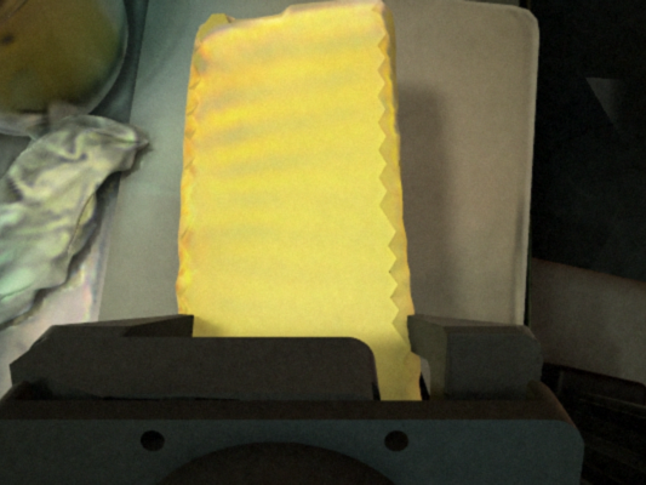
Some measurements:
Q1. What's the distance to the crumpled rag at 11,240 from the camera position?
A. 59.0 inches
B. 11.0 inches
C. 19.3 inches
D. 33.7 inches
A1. B

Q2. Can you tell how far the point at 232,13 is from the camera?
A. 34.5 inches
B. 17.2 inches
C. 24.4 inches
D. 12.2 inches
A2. D

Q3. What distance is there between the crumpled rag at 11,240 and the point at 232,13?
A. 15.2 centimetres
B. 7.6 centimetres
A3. A

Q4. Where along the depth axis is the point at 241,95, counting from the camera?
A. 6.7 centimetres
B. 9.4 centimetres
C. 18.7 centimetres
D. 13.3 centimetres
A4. C

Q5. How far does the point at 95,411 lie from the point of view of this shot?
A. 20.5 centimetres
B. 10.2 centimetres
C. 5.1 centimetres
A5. B

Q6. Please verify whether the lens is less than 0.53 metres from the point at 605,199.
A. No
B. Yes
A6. A

